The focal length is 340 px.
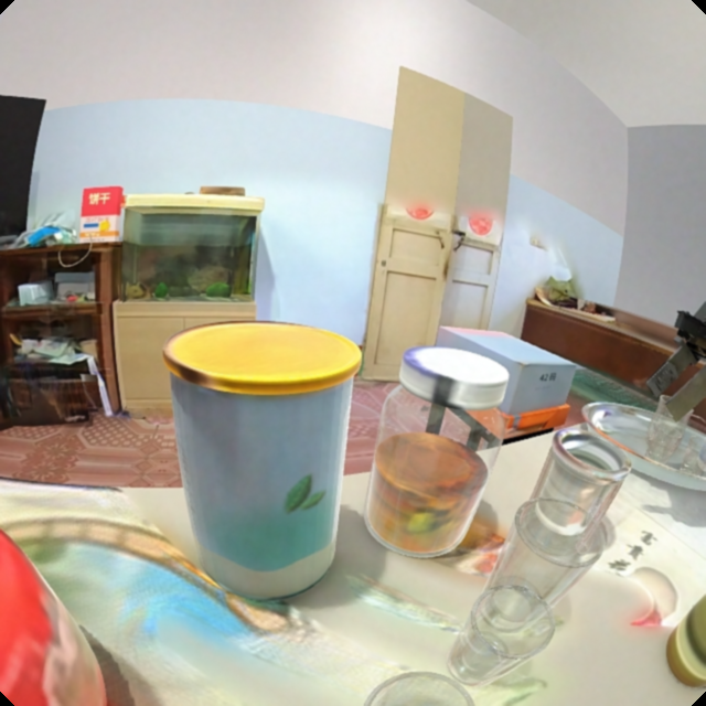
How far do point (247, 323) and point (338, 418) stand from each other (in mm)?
96

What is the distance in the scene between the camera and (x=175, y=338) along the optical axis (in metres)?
0.164

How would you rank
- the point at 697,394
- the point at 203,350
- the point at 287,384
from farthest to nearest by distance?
1. the point at 697,394
2. the point at 203,350
3. the point at 287,384

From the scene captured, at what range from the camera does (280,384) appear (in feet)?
0.418

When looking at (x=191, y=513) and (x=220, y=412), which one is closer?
(x=220, y=412)

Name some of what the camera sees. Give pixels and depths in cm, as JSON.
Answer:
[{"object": "jar", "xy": [402, 503], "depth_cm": 21.1}, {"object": "tall tea can", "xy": [250, 535], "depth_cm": 15.0}, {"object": "small glass", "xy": [482, 640], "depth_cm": 10.7}, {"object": "silver-rimmed container", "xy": [586, 458], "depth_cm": 24.4}]

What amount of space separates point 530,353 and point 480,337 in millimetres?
104

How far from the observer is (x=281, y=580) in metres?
0.166

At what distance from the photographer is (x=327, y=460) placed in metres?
0.159

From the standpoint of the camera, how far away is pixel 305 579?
176 mm

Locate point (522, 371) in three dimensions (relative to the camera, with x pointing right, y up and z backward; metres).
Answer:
(0.243, -0.026, -0.442)

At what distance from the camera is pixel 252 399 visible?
12.9cm

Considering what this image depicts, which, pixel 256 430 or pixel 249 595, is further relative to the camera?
pixel 249 595

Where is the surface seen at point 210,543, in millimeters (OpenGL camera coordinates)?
(-81, -108, -159)

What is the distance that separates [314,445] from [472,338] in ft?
1.594

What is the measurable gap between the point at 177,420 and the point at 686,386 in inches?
15.62

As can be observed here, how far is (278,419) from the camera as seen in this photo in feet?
0.442

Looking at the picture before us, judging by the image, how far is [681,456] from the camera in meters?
0.357
